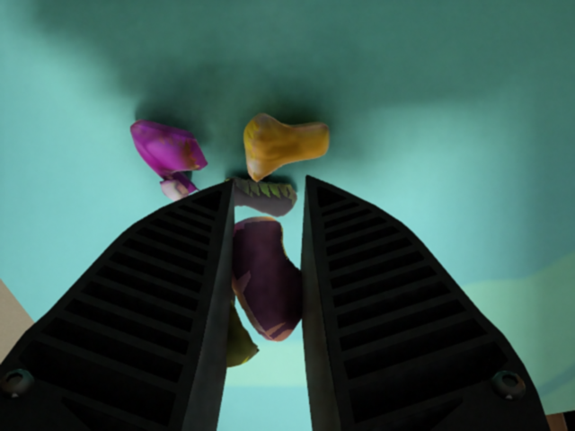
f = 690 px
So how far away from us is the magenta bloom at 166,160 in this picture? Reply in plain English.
The z-distance from the camera to the magenta bloom at 166,160 is 156mm.

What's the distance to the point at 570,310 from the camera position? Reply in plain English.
In camera coordinates, the point at 570,310 has a depth of 204mm.

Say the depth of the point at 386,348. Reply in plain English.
The point at 386,348 appears at a camera distance of 84mm.

